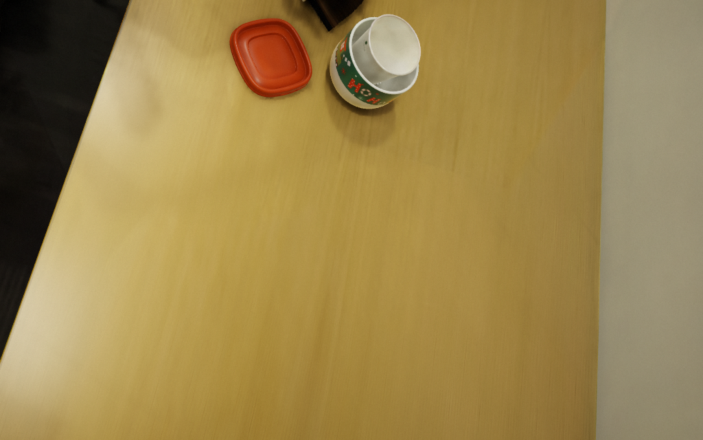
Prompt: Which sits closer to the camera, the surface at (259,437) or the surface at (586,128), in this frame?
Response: surface at (259,437)

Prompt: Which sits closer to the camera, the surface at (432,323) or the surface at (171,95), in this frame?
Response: surface at (171,95)

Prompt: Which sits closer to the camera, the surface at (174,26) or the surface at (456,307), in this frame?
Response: surface at (174,26)

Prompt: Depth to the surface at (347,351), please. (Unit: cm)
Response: 85.0

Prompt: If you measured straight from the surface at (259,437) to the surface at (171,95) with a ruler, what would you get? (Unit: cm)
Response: 45.3

